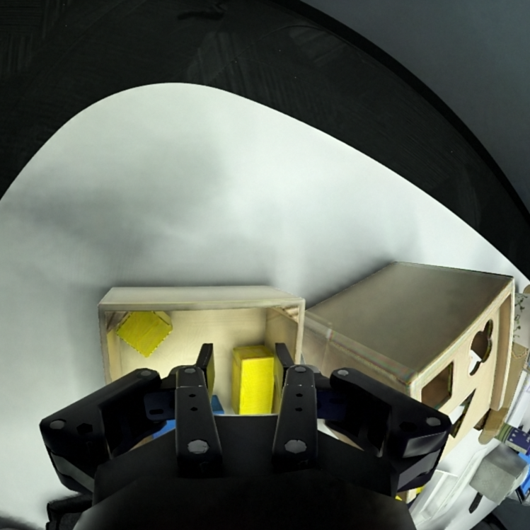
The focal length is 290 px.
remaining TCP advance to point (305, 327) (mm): 64
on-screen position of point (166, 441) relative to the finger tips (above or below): below
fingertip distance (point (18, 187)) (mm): 216
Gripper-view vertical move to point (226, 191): up
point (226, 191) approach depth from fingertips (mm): 75
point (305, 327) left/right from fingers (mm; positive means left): -51
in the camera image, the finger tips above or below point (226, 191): below
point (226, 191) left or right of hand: left
